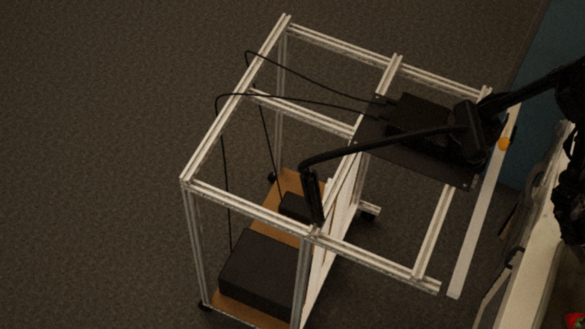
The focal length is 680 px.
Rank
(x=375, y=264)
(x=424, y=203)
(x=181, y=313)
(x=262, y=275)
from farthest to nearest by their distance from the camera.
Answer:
(x=424, y=203)
(x=181, y=313)
(x=262, y=275)
(x=375, y=264)

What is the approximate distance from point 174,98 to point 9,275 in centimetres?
73.7

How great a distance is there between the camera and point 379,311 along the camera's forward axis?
6.116 feet

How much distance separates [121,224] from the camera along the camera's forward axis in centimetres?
198.9

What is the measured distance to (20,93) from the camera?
7.323ft

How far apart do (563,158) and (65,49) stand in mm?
1689

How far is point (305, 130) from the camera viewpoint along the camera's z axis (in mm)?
2174

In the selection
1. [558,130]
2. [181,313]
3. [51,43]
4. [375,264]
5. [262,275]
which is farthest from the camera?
[51,43]

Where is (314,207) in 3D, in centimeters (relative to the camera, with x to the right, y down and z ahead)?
(3.6, 7.0, 111.0)

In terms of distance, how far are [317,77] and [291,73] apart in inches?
3.46

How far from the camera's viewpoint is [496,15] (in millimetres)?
2452

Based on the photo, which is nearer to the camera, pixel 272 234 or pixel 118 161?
pixel 272 234

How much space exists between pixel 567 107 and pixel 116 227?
4.542 feet

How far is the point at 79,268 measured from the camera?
1.915m

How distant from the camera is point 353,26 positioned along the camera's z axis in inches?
94.98

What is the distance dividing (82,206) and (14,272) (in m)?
0.260

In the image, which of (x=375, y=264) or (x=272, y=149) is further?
(x=272, y=149)

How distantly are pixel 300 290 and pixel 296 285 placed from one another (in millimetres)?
22

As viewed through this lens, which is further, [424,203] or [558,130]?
[424,203]

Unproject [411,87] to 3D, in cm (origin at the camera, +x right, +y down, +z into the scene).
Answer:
(39.6, -25.7, 227.4)

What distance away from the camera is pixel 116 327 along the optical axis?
1829 mm

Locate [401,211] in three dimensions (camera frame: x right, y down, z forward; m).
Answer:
(0.322, 0.139, 2.028)

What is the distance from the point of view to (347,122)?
219.4cm
